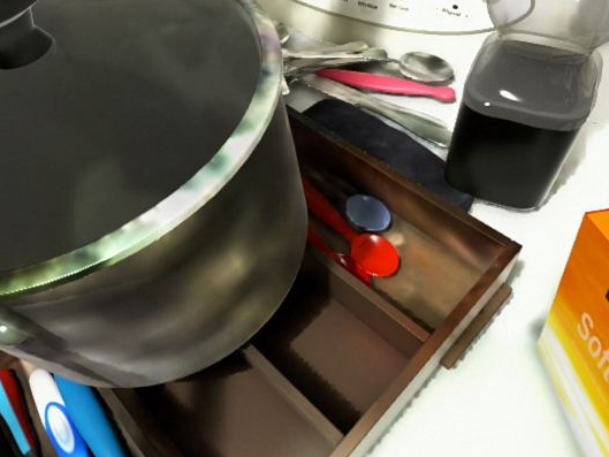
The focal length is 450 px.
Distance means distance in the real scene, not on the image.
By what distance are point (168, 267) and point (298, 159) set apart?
21.3 cm

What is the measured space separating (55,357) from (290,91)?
0.35 m

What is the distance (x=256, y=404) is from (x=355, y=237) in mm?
125

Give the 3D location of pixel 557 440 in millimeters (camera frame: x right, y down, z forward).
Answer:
(143, 120, 243)

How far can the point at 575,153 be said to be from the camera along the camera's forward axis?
1.218ft

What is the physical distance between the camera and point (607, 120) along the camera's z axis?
386 mm

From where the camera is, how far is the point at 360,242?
30.3cm

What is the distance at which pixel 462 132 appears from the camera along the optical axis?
30.5 cm

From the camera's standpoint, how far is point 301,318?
0.29m

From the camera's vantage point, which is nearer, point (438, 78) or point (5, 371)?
point (5, 371)

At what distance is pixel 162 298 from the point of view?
16.9 centimetres

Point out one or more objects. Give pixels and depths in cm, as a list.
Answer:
- gray saucepan (139, 311): 16.8 cm
- red spoon (364, 246): 30.3 cm
- red blue utensil (1, 383): 27.8 cm

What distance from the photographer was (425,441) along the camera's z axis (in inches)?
9.85

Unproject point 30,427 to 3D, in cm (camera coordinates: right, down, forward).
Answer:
(-15.9, 11.6, 26.3)

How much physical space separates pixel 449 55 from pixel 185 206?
388mm

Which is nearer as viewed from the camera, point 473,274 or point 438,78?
point 473,274

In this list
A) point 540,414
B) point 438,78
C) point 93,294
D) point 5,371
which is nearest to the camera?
point 93,294

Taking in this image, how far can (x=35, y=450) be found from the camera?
0.834 feet
